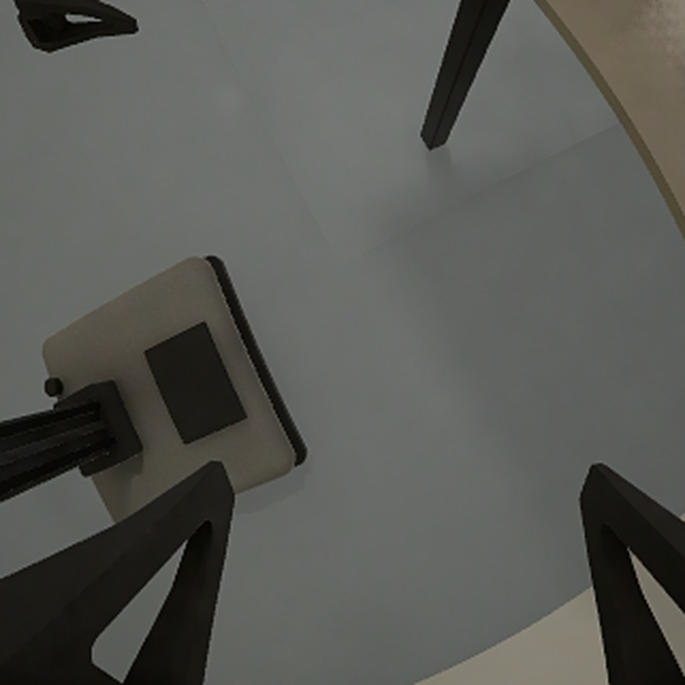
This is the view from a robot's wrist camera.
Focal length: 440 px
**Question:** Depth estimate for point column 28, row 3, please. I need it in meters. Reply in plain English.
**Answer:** It's about 0.153 m away.

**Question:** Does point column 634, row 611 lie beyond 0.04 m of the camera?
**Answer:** yes

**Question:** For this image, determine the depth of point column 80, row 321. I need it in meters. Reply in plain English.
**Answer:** About 0.850 m from the camera.

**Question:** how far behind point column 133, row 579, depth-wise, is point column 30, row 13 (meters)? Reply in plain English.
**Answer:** Something like 0.097 m.

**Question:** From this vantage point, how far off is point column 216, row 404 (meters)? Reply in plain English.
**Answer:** That's 0.820 m.

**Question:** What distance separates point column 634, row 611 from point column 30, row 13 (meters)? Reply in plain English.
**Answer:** It's about 0.361 m.

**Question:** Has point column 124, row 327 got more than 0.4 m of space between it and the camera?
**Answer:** yes

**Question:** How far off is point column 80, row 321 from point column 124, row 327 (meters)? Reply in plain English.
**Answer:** It's about 0.127 m.

